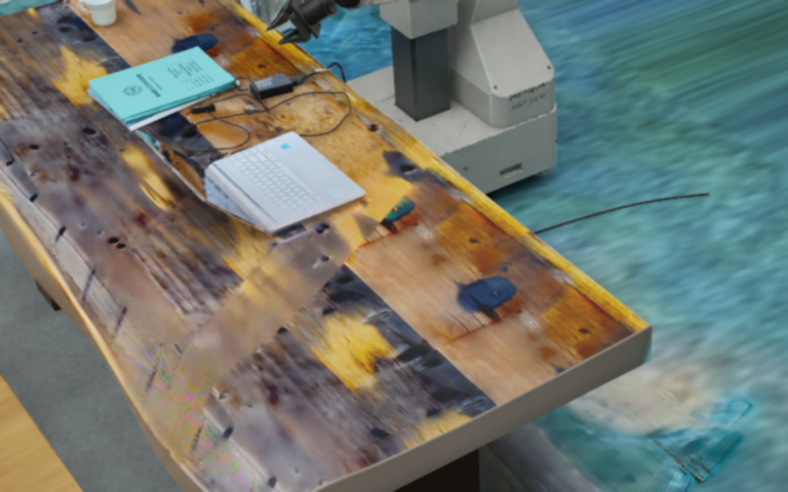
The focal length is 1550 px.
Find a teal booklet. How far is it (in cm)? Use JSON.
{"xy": [203, 71], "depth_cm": 375.3}
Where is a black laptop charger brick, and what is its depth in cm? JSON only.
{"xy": [263, 85], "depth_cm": 366.7}
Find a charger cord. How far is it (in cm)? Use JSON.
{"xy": [210, 108], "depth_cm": 363.6}
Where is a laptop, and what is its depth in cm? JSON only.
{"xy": [278, 197], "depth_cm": 331.3}
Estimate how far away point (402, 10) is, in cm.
416.6
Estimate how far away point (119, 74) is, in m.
3.762
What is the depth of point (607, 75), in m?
5.010
